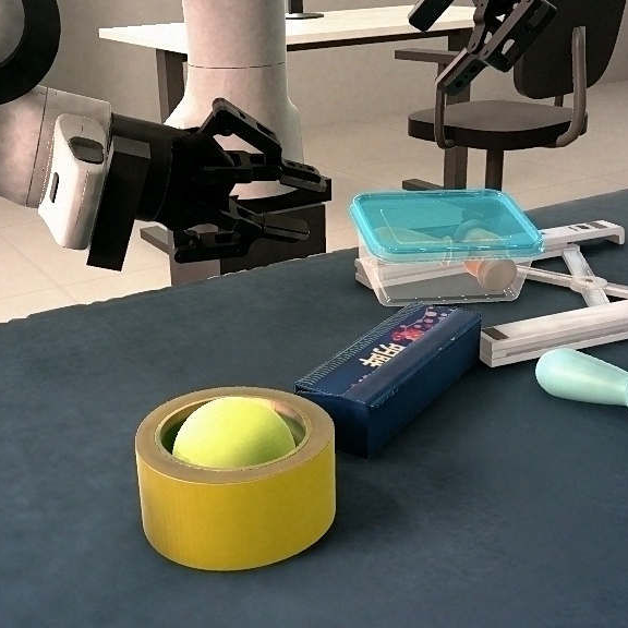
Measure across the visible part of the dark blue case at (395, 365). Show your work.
True size ≈ 6.5 cm
Opposite edges: (370, 330), (425, 406)
Size in pixels = √((425 − 370)² + (406 − 330)²) = 94 px
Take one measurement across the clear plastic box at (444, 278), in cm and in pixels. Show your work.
True size ≈ 12.9 cm
Opposite edges: (363, 266), (520, 290)
Size in pixels = √((520 − 363)² + (290 − 266)²) = 159 px
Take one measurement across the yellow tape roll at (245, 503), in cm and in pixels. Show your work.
True size ≈ 9.8 cm
Opposite edges: (138, 480), (334, 476)
Size in pixels = √((334 − 138)² + (480 − 476)²) = 196 px
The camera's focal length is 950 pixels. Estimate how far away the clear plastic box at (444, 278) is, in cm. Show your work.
Depth = focal length × true size / size in pixels = 950 × 12.9 / 159 = 77.1 cm
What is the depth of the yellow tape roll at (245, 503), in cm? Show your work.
Depth = focal length × true size / size in pixels = 950 × 9.8 / 196 = 47.5 cm
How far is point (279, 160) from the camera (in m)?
0.725
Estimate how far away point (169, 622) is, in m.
0.427
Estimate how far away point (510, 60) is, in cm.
72.0
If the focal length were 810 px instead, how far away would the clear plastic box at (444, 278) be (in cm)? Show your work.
Depth = focal length × true size / size in pixels = 810 × 12.9 / 159 = 65.7 cm
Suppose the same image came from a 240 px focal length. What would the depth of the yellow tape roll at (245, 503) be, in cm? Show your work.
Depth = focal length × true size / size in pixels = 240 × 9.8 / 196 = 12.0 cm
